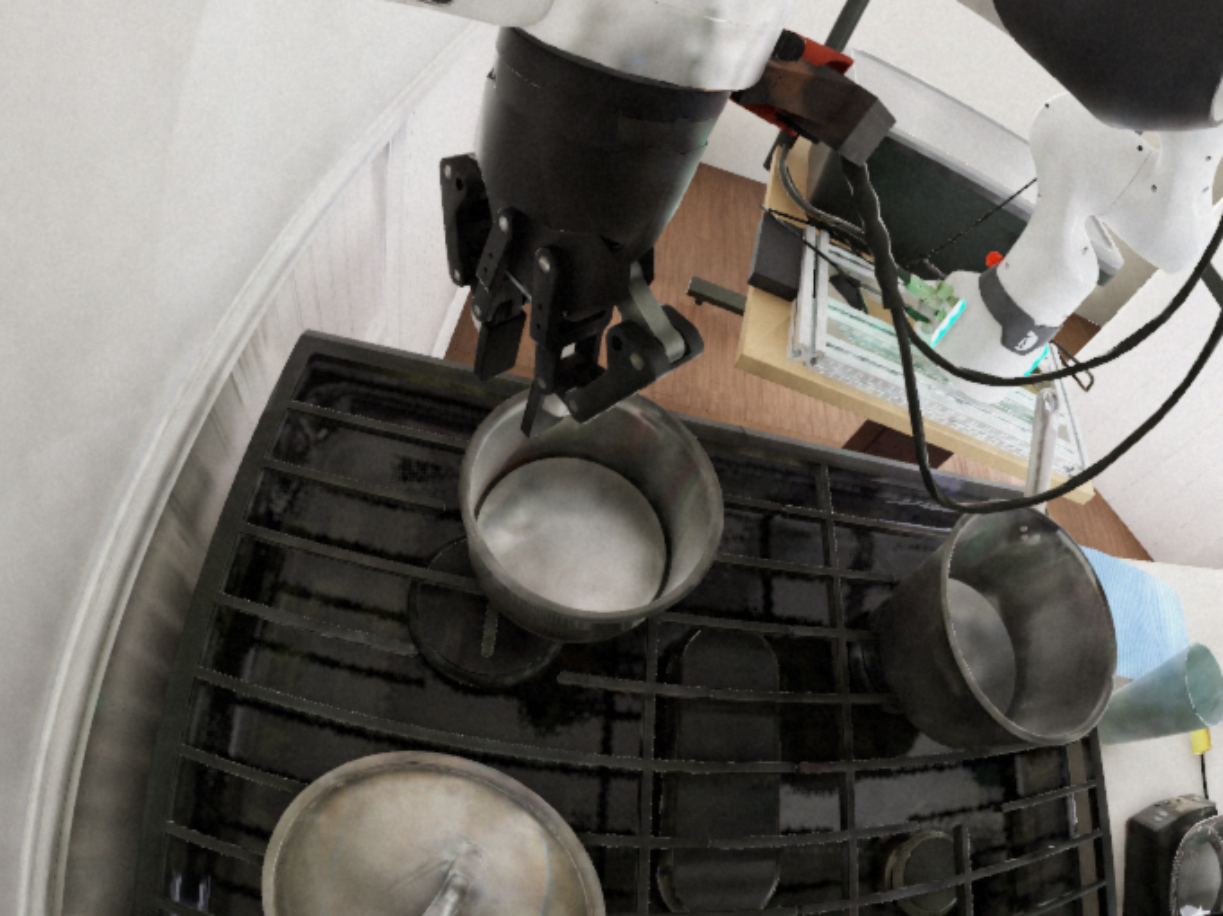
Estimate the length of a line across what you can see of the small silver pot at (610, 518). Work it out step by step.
Actual span ~ 15.1 cm
Edges: (461, 511), (723, 524)
Span in pixels = sqrt((723 - 461)**2 + (524 - 511)**2) = 262 px
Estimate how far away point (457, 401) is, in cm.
48.8
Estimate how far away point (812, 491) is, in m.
0.566
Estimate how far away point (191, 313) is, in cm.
37.2
